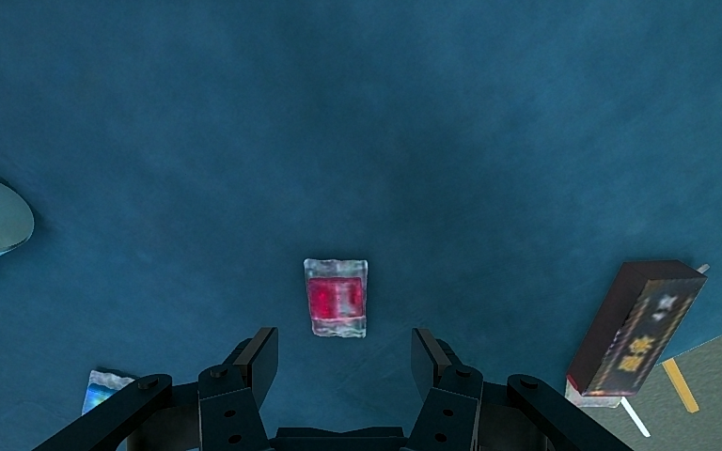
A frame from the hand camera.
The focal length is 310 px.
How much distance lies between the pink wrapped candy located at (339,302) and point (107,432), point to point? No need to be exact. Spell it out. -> Fifteen centimetres
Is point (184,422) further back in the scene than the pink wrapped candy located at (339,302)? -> No
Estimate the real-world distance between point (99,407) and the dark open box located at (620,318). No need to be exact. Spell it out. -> Twenty-eight centimetres
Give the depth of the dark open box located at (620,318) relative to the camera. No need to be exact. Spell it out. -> Twenty-one centimetres
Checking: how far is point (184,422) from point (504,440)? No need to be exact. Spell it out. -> Nine centimetres
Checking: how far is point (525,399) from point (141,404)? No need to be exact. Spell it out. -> Eleven centimetres
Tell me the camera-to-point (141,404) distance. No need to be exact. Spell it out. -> Eight centimetres
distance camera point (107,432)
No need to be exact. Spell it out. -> Seven centimetres
